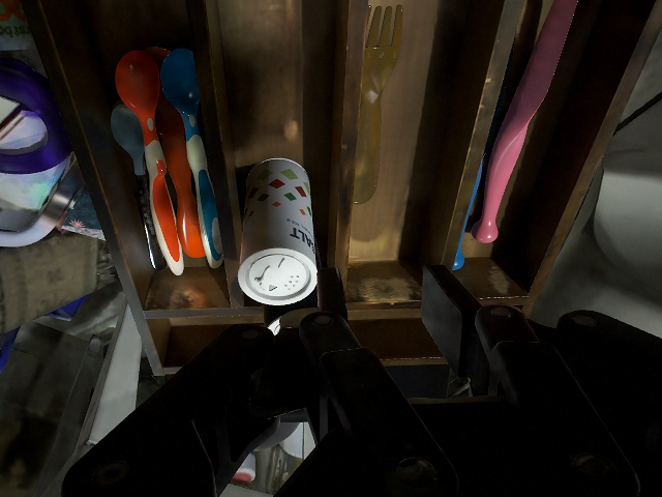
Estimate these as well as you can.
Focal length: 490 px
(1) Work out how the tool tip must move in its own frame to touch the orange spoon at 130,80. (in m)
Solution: 0.112 to the left / 0.070 up / 0.110 forward
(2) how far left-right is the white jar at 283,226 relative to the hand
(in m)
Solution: 0.034 to the left
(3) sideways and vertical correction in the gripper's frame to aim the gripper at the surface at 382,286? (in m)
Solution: 0.035 to the right / 0.070 down
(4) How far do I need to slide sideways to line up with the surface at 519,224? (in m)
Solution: 0.135 to the right
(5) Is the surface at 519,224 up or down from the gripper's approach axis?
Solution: down
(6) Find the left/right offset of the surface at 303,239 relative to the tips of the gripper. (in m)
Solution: 0.024 to the left
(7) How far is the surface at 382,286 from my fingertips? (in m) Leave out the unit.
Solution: 0.185
